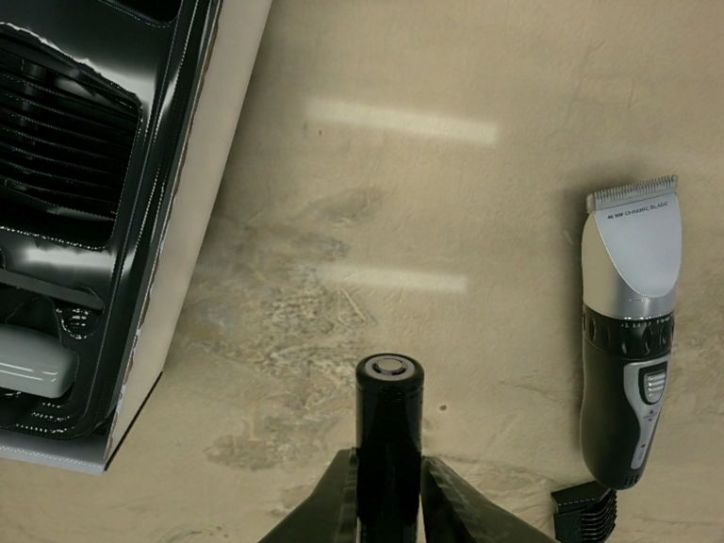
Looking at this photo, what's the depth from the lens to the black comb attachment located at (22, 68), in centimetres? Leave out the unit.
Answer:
11.3
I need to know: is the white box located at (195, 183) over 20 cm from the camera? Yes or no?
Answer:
No
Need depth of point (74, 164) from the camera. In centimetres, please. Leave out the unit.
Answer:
11.9
